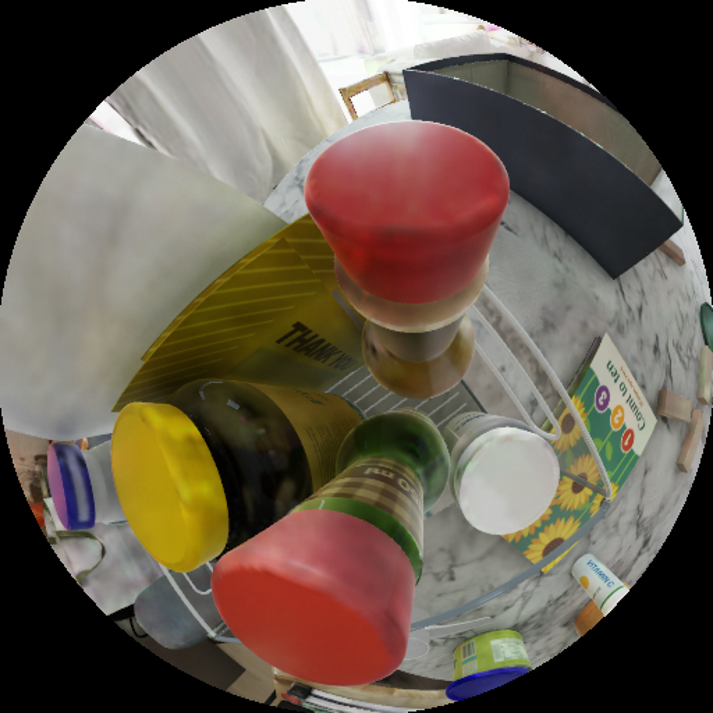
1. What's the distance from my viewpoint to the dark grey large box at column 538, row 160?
13.5 centimetres
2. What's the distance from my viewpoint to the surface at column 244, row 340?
8.6 centimetres
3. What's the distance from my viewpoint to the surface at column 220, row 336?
7.6 centimetres
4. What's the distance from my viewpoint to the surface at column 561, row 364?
16.2 centimetres
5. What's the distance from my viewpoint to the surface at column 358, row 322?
13.0 centimetres
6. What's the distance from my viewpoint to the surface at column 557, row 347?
16.5 centimetres
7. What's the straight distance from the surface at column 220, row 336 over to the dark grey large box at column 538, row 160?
28.5 centimetres
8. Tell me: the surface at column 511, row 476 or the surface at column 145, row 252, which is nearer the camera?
The surface at column 145, row 252
